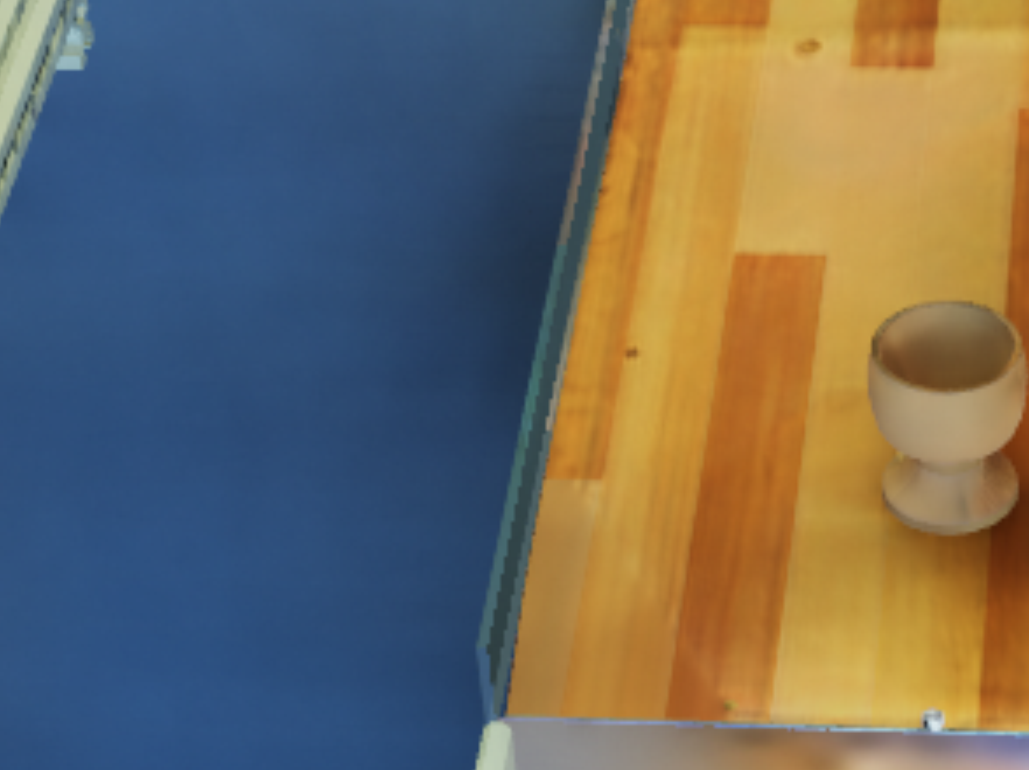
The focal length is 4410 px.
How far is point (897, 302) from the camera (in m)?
1.423
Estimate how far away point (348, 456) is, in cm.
187.5
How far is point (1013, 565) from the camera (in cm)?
131.7
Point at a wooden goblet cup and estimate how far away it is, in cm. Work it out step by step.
Pixel: (943, 386)
Endpoints: (948, 301), (948, 535)
Span in pixels = 535 - 301 = 234 px
Actual span ~ 7.1 cm
Depth = focal length * actual span / span in pixels = 4410 * 7.1 / 234 = 133.8 cm
